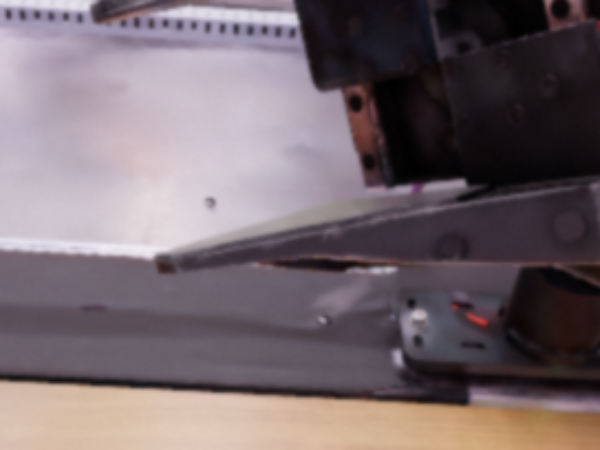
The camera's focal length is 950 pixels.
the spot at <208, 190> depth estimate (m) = 0.757
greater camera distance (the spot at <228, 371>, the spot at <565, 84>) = spot at <228, 371>
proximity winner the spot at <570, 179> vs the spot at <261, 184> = spot at <570, 179>
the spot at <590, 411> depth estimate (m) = 0.617
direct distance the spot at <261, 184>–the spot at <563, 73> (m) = 0.527
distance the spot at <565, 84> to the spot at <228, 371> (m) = 0.388
